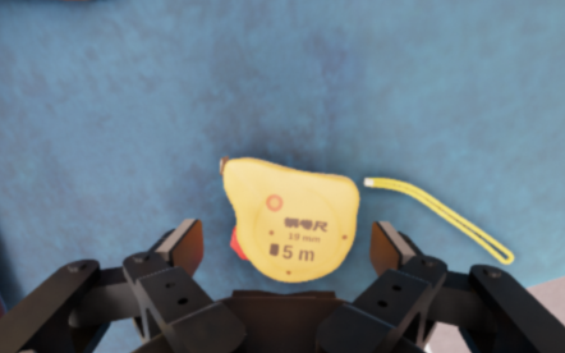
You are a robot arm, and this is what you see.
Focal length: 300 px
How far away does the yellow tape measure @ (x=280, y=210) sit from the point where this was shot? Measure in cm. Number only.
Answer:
15.7
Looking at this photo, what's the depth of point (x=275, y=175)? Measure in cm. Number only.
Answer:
15.6
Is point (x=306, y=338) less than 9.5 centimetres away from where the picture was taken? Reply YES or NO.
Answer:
YES.
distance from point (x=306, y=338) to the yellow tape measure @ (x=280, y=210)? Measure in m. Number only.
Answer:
0.091
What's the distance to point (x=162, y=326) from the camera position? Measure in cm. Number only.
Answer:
6.8
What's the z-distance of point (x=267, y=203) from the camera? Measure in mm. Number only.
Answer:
157
